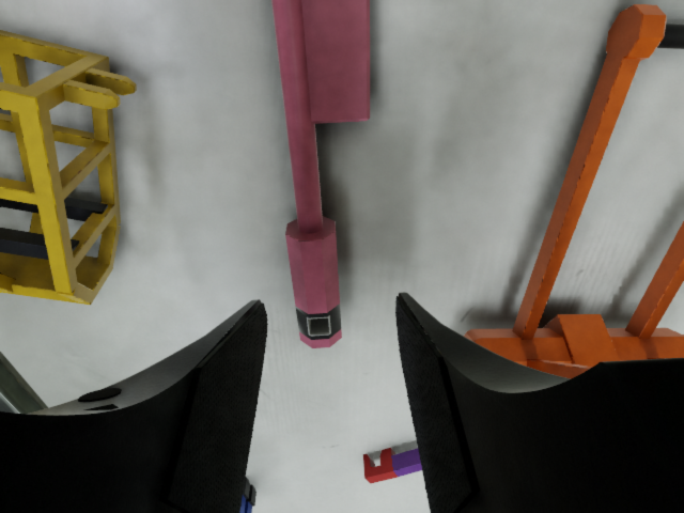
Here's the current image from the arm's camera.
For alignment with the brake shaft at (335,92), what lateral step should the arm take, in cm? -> 0.5 to the right
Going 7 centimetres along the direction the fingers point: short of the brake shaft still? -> no
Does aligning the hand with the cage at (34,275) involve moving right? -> no
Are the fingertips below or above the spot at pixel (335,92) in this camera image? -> below
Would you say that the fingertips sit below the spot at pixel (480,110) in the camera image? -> yes
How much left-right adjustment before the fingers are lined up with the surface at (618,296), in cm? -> 15.0 to the right
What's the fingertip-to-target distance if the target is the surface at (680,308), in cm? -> 20.5
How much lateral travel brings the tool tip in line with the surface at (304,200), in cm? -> 0.8 to the left
